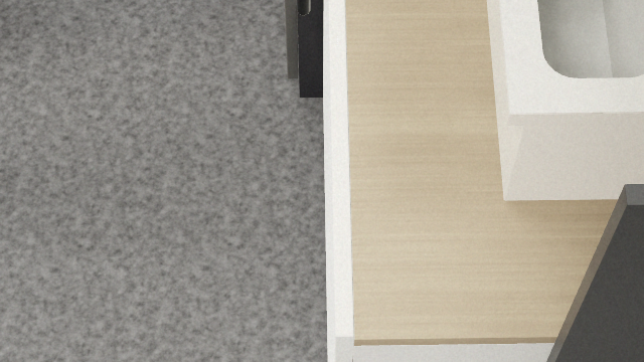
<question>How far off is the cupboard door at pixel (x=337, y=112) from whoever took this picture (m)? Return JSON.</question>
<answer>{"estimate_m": 0.96}</answer>
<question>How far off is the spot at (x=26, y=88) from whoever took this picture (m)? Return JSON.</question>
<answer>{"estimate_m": 1.53}</answer>
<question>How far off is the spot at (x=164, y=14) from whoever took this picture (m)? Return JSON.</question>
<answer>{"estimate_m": 1.57}</answer>
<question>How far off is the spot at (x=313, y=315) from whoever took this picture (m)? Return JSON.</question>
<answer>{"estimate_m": 1.40}</answer>
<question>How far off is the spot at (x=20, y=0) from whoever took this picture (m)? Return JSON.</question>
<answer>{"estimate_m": 1.58}</answer>
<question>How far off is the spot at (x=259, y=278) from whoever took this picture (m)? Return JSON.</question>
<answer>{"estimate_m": 1.42}</answer>
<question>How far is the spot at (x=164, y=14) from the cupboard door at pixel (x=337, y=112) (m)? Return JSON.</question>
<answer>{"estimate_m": 0.66}</answer>
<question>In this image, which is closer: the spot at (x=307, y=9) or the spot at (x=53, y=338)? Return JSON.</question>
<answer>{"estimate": "spot at (x=307, y=9)"}</answer>
